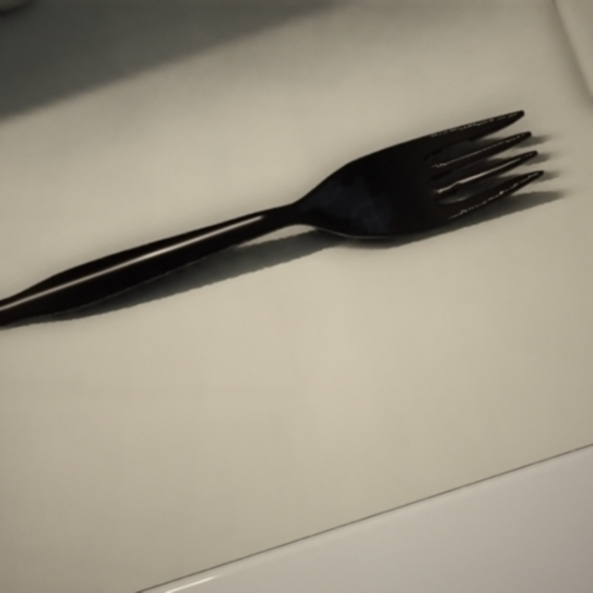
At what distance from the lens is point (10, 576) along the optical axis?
38.1cm

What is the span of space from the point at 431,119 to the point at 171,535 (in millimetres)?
124

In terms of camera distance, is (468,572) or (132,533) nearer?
(468,572)

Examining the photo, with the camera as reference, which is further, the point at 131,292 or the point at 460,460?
the point at 131,292

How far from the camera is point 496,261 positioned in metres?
0.38

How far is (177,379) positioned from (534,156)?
0.343 ft

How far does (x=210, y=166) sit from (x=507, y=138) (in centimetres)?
7.8

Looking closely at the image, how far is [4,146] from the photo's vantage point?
0.42m

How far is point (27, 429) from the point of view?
392 mm

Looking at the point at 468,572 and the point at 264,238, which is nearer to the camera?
the point at 468,572

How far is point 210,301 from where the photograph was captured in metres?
0.39

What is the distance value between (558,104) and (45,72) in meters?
0.14

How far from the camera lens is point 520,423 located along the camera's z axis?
0.37m

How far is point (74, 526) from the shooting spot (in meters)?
0.38

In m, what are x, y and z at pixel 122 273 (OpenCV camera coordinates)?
(-0.044, -0.006, 0.391)

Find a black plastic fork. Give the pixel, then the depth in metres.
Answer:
(377,179), 0.391 metres

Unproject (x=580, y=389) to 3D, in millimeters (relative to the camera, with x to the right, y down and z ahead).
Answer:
(68, 22, 370)

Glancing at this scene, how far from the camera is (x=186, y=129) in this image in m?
0.41
